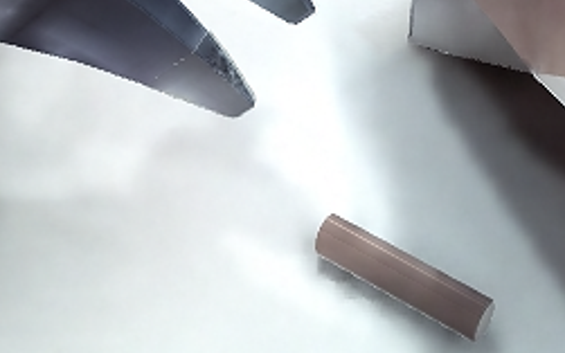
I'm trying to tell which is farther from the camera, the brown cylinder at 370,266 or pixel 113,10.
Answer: brown cylinder at 370,266
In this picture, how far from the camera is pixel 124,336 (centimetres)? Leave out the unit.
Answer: 38.6
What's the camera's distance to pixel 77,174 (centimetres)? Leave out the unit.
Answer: 43.5
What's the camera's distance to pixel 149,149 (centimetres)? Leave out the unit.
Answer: 44.6
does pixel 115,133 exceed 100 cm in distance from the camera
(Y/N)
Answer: N
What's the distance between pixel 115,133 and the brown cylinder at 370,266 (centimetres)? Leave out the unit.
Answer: 10.9
